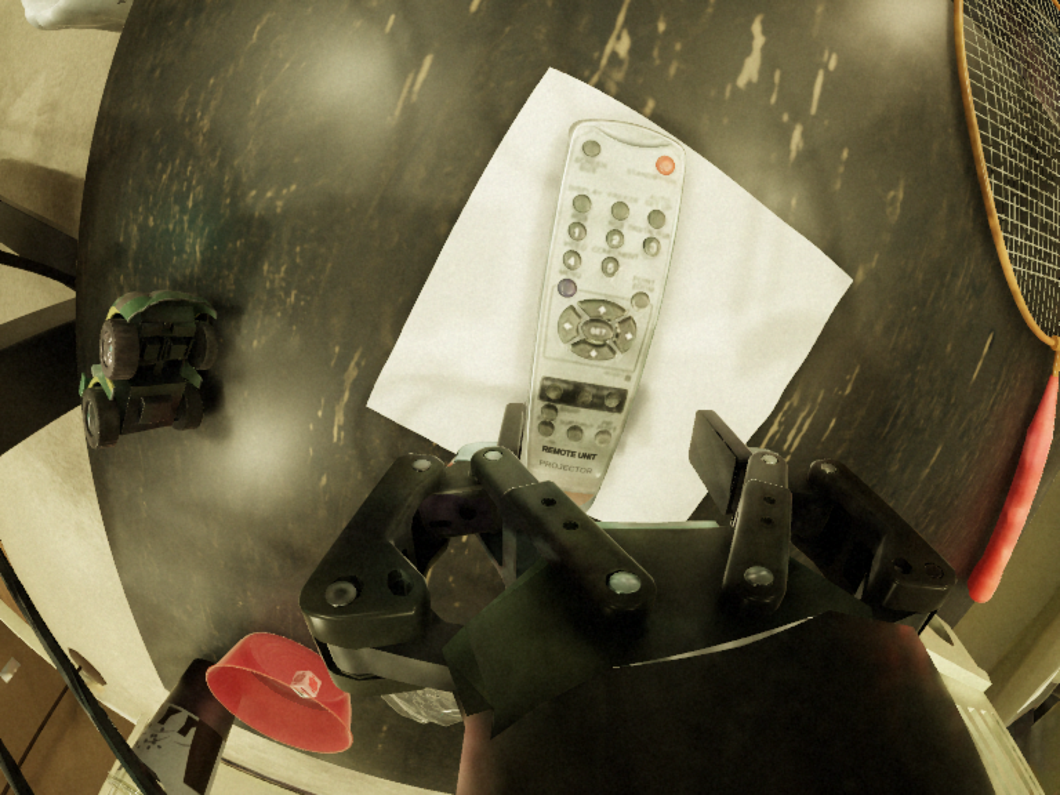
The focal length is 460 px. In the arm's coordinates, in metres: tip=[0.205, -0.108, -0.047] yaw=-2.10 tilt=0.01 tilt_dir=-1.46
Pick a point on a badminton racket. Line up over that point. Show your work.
Badminton racket: at (1012, 515)
Going straight down, the gripper lands at: (604, 410)
Error right in the image ≈ 0.355 m
Error up in the image ≈ -0.082 m
Image right, in the arm's axes = (cos(yaw), sin(yaw)) = (cos(-2.10), sin(-2.10)) = (-0.505, -0.863)
Image up, in the arm's axes = (-sin(yaw), cos(yaw)) = (0.863, -0.505)
Move = error right × image right + error up × image up = 0.355 × (-0.505, -0.863) + (-0.082) × (0.863, -0.505) = (-0.250, -0.265) m
New position = tip + move = (0.205, -0.108) + (-0.250, -0.265) = (-0.045, -0.373) m
Length of the move = √((-0.250)² + (-0.265)²) = 0.364 m
Lined up already (within 0.02 m)? 0.364 ≥ 0.02, so no
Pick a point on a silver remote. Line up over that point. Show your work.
Silver remote: at (578, 291)
Going straight down, the gripper lands at: (604, 410)
Error right in the image ≈ -0.014 m
Error up in the image ≈ 0.047 m
Image right, in the arm's axes = (cos(yaw), sin(yaw)) = (cos(-2.10), sin(-2.10)) = (-0.505, -0.863)
Image up, in the arm's axes = (-sin(yaw), cos(yaw)) = (0.863, -0.505)
Move = error right × image right + error up × image up = -0.014 × (-0.505, -0.863) + 0.047 × (0.863, -0.505) = (0.048, -0.012) m
New position = tip + move = (0.205, -0.108) + (0.048, -0.012) = (0.253, -0.120) m
Length of the move = √(0.048² + (-0.012)²) = 0.049 m
Lined up already (within 0.02 m)? 0.049 ≥ 0.02, so no
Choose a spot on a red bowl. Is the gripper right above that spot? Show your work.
Red bowl: at (265, 682)
Going straight down, the gripper lands at: (604, 410)
Error right in the image ≈ -0.244 m
Error up in the image ≈ -0.263 m
Image right, in the arm's axes = (cos(yaw), sin(yaw)) = (cos(-2.10), sin(-2.10)) = (-0.505, -0.863)
Image up, in the arm's axes = (-sin(yaw), cos(yaw)) = (0.863, -0.505)
Move = error right × image right + error up × image up = -0.244 × (-0.505, -0.863) + (-0.263) × (0.863, -0.505) = (-0.104, 0.343) m
New position = tip + move = (0.205, -0.108) + (-0.104, 0.343) = (0.101, 0.235) m
Length of the move = √((-0.104)² + 0.343²) = 0.358 m
Lined up (within 0.02 m)? 0.358 ≥ 0.02, so no
